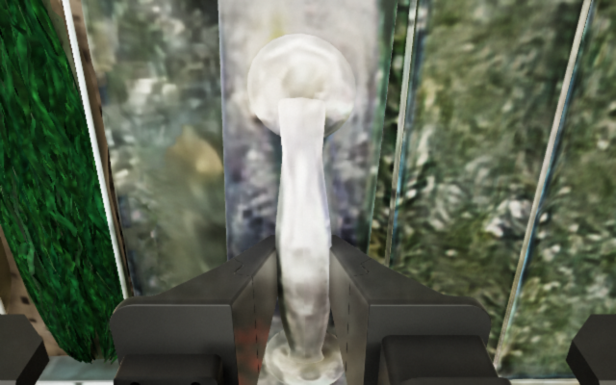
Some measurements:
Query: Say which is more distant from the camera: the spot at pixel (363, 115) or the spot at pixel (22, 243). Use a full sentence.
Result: Out of the spot at pixel (363, 115) and the spot at pixel (22, 243), the one further from the camera is the spot at pixel (22, 243).
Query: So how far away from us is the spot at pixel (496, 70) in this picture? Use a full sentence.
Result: Along the camera's viewing axis, the spot at pixel (496, 70) is 199 mm out.
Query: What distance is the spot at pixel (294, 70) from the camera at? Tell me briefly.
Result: The depth of the spot at pixel (294, 70) is 155 mm.
